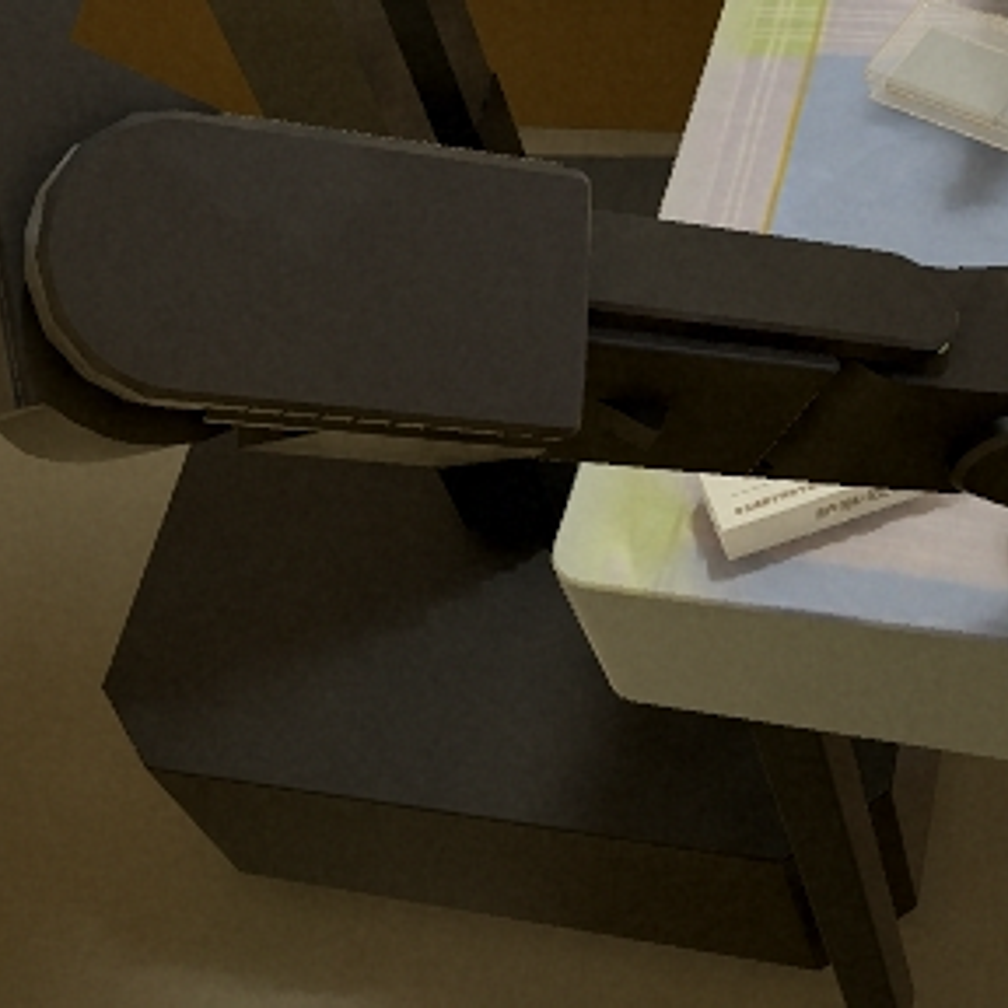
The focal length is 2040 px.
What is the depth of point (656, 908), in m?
1.49
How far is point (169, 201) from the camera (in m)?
0.55
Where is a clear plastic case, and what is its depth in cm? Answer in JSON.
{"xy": [981, 82], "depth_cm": 96.3}
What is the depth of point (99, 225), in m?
0.55
